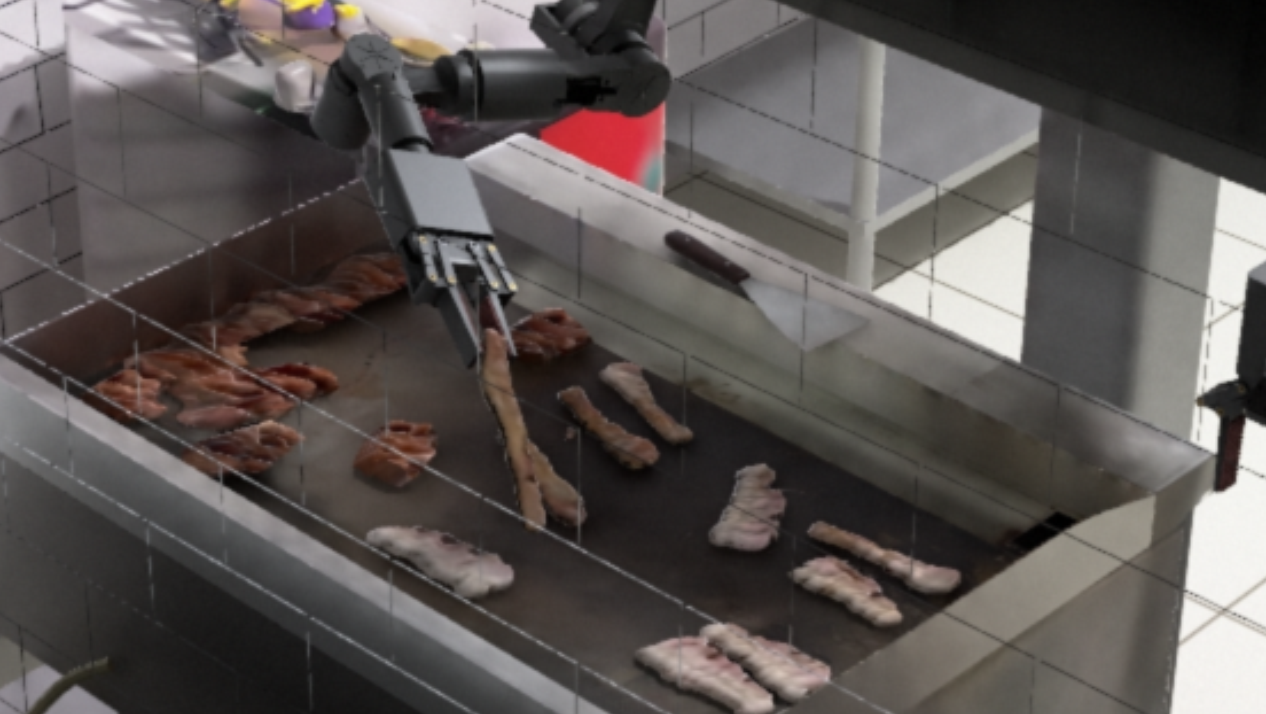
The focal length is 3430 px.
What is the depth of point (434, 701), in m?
2.803
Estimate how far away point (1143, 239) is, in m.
3.336
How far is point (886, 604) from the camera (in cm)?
294.0
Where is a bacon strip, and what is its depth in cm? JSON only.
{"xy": [528, 485], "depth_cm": 300.8}
